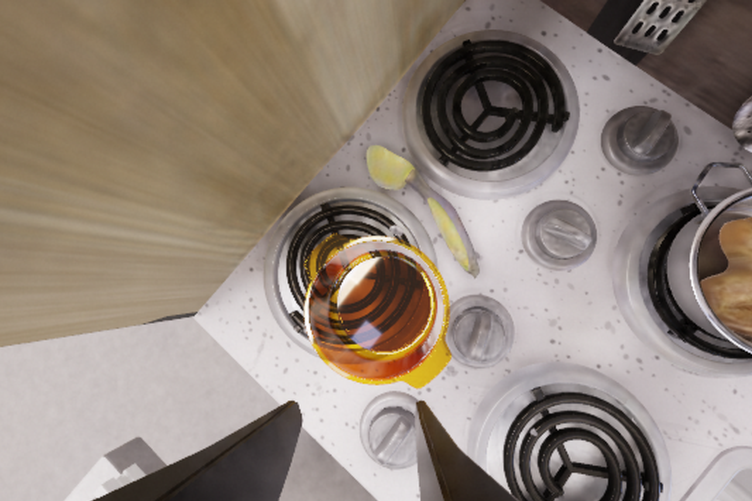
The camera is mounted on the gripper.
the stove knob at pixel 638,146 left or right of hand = Right
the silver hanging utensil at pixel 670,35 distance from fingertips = 27.5 centimeters
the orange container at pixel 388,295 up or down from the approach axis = Down
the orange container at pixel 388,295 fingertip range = 11.0 centimeters
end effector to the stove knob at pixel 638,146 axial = 16.0 centimeters
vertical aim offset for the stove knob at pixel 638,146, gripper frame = Up 5.6 centimeters
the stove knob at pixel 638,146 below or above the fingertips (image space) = Above
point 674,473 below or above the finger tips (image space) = Below
